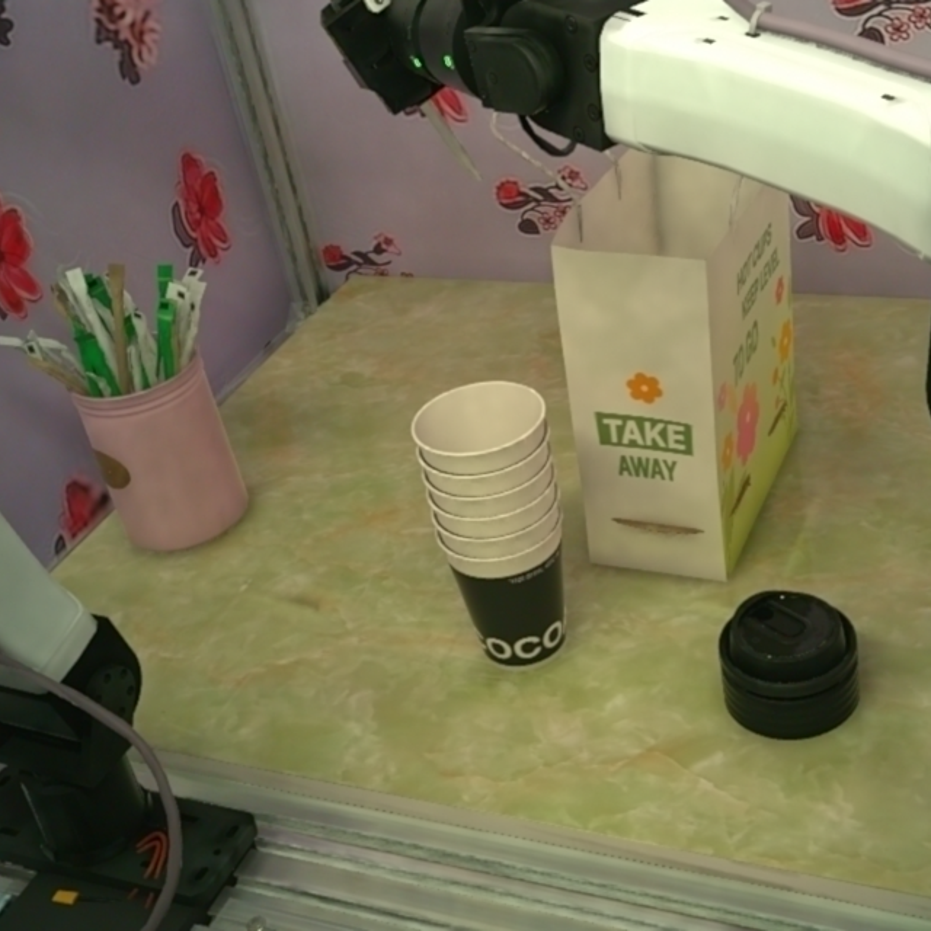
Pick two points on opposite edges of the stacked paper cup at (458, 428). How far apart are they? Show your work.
Actual size ≈ 8.6 cm
Endpoints: (412, 428), (543, 428)
Size in the image = 543 - 412 = 131 px
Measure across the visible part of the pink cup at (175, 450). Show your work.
Actual size ≈ 10.4 cm
Endpoints: (102, 476), (225, 433)
Size in the image = sqrt((225 - 102)^2 + (476 - 433)^2) = 130 px
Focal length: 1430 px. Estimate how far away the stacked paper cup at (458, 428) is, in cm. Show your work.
Distance = focal length * actual size / size in the image = 1430 * 8.6 / 131 = 93.9 cm
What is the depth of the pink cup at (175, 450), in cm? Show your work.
Distance = focal length * actual size / size in the image = 1430 * 10.4 / 130 = 114.4 cm
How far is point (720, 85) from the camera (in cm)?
55.3
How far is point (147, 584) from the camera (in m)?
1.17
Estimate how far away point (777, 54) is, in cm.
54.1
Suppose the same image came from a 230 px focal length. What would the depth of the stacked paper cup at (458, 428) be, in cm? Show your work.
Distance = focal length * actual size / size in the image = 230 * 8.6 / 131 = 15.1 cm
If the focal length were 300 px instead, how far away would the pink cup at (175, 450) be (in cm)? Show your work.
Distance = focal length * actual size / size in the image = 300 * 10.4 / 130 = 24.0 cm
